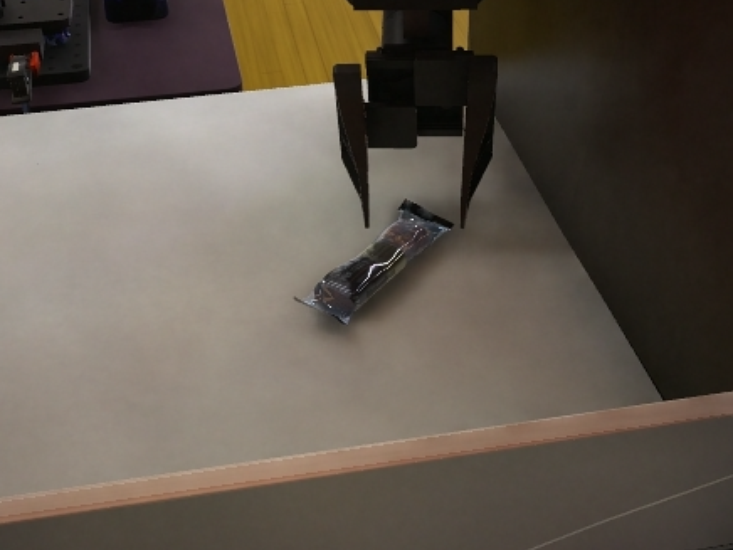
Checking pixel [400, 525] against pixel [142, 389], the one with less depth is pixel [400, 525].
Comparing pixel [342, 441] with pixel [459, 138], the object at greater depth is pixel [459, 138].
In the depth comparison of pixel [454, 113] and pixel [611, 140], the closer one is pixel [611, 140].
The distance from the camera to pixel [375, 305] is 86.6 cm.
